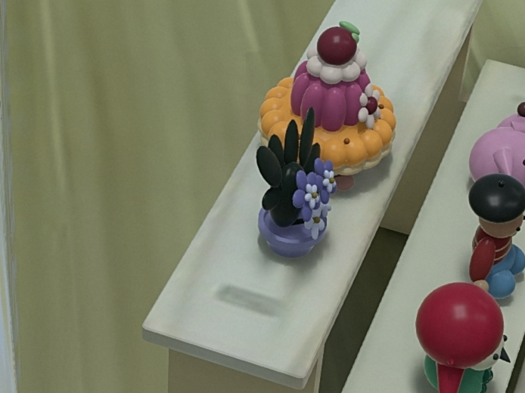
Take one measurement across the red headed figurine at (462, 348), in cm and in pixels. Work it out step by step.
True size ≈ 3.5 cm
Edges: (425, 357), (507, 339)
Size in the image = sqrt((507 - 425)^2 + (357 - 339)^2) = 84 px
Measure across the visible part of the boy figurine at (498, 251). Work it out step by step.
True size ≈ 5.6 cm
Edges: (498, 173), (498, 298)
Size in the image = 298 - 173 = 125 px
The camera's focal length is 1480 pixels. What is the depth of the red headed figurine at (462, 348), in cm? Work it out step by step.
Depth = focal length * true size / size in the image = 1480 * 3.5 / 84 = 61.7 cm
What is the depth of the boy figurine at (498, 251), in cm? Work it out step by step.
Depth = focal length * true size / size in the image = 1480 * 5.6 / 125 = 66.3 cm
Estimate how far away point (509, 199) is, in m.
0.620
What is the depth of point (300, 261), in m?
0.578
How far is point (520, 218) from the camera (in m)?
0.629
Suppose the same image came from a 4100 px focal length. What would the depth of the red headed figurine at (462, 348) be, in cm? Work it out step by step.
Depth = focal length * true size / size in the image = 4100 * 3.5 / 84 = 170.8 cm
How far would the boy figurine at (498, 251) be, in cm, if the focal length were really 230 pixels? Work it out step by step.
Depth = focal length * true size / size in the image = 230 * 5.6 / 125 = 10.3 cm
